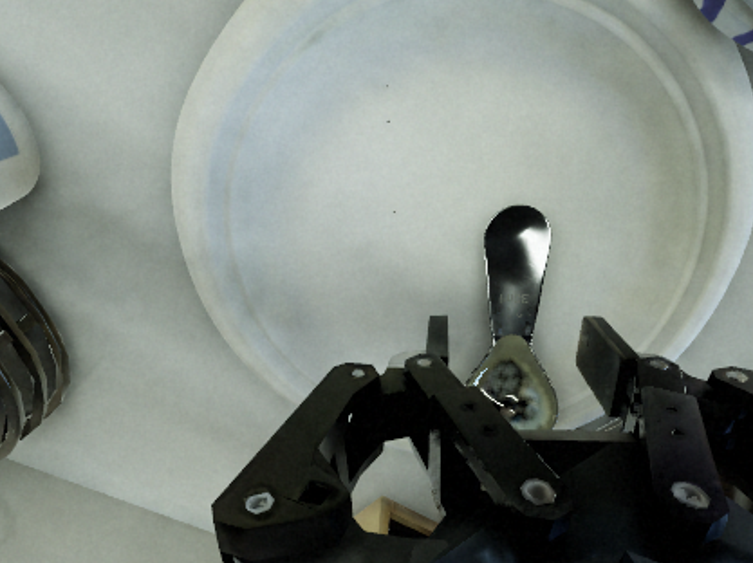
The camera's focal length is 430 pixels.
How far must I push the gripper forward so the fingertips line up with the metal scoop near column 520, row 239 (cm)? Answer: roughly 2.9 cm
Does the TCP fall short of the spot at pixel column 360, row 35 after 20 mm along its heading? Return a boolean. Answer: false
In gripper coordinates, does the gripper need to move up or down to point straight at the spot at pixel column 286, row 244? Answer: up
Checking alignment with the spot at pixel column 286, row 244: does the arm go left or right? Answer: left
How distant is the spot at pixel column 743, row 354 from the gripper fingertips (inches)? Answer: roughly 5.6 in
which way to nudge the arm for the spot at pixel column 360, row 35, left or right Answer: left
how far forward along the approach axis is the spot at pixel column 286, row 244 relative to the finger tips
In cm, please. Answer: roughly 3.2 cm
